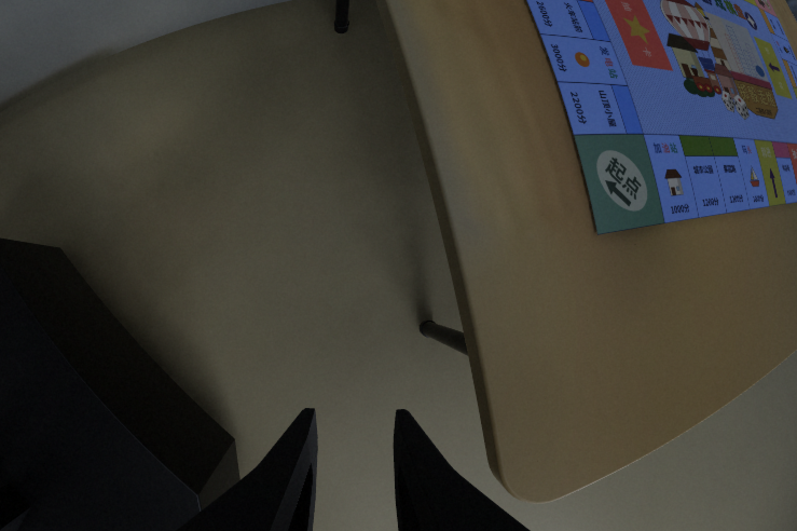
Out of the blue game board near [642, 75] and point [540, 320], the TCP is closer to point [540, 320].
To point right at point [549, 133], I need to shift 105 mm right and 69 mm up.
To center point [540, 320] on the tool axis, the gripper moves 93 mm right and 21 mm down.
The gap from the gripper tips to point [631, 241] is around 193 mm.
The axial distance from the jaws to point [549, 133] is 133 mm.
